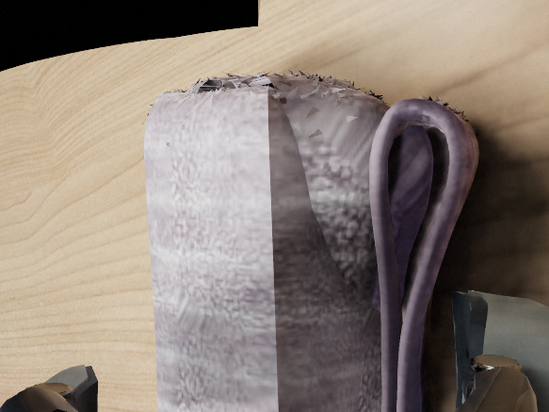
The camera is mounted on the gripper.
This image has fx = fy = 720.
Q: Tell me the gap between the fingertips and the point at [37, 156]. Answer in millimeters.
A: 225
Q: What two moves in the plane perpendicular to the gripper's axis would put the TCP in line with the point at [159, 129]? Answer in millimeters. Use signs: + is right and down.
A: (-27, -62)
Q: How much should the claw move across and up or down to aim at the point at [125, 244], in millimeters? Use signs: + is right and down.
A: (-62, -21)
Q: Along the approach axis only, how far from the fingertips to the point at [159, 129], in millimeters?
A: 7
